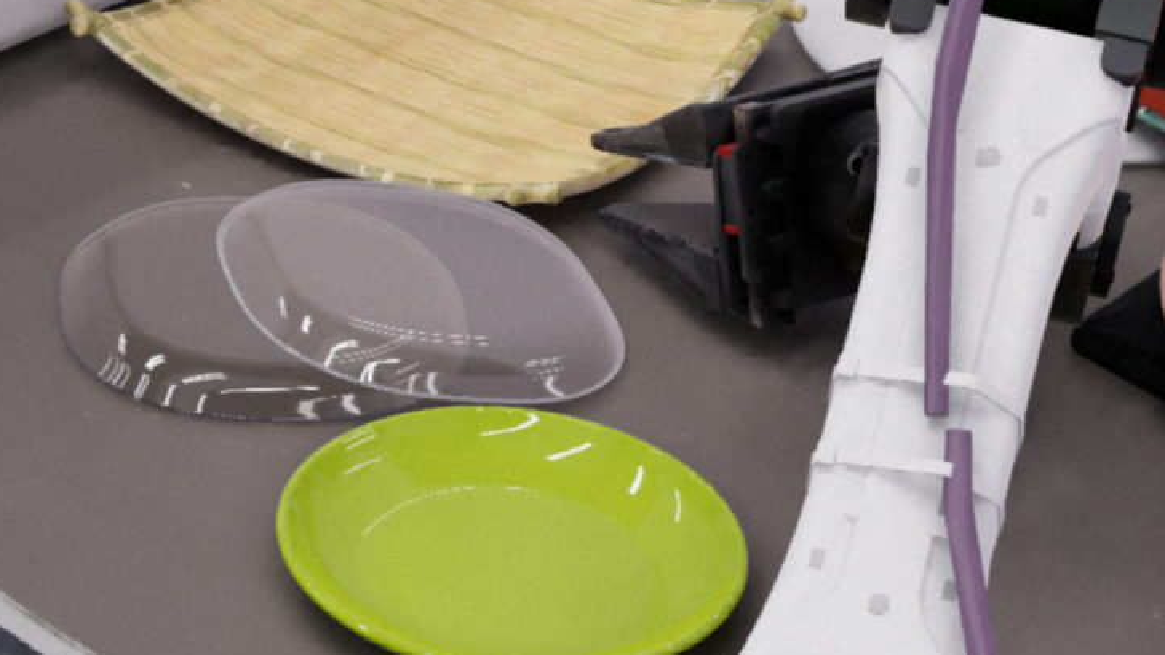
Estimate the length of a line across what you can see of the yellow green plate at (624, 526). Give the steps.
True span ~ 15.3 cm
Edges: (278, 543), (746, 543)
Apparent span = 746 - 278 = 468 px
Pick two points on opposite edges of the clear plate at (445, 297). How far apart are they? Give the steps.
True span ~ 14.0 cm
Edges: (222, 266), (613, 315)
Apparent span = sqrt((613 - 222)**2 + (315 - 266)**2) = 394 px
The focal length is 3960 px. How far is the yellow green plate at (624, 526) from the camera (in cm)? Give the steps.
Depth = focal length * true span / apparent span = 3960 * 15.3 / 468 = 129.5 cm
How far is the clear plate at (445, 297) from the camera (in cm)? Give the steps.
Depth = focal length * true span / apparent span = 3960 * 14.0 / 394 = 140.7 cm
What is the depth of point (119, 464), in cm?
132.1
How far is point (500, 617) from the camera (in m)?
1.266
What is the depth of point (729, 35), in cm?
159.9
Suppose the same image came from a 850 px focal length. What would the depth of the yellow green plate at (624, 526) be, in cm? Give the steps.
Depth = focal length * true span / apparent span = 850 * 15.3 / 468 = 27.8 cm
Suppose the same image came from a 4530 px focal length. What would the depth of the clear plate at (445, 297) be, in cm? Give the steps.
Depth = focal length * true span / apparent span = 4530 * 14.0 / 394 = 161.0 cm
